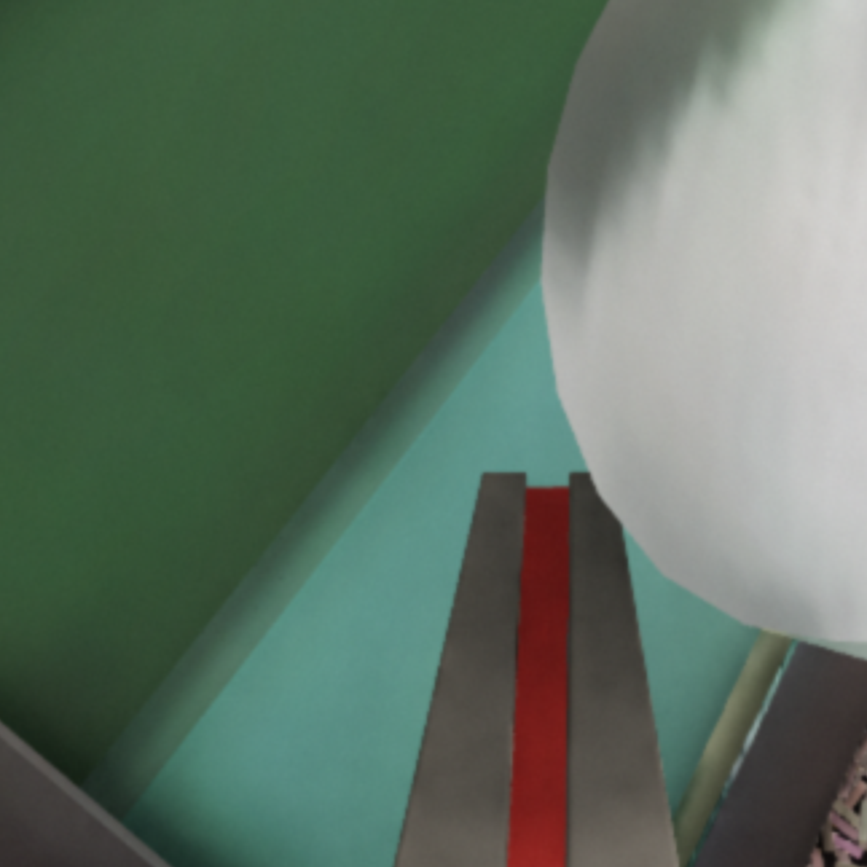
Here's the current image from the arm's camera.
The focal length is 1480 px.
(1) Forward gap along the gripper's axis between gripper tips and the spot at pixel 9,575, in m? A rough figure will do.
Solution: 0.12 meters.
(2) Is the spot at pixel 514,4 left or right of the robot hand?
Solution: Left.
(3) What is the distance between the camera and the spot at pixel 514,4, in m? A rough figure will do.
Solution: 0.36 meters.
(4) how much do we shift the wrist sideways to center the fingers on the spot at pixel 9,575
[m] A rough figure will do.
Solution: Left: 0.12 meters.
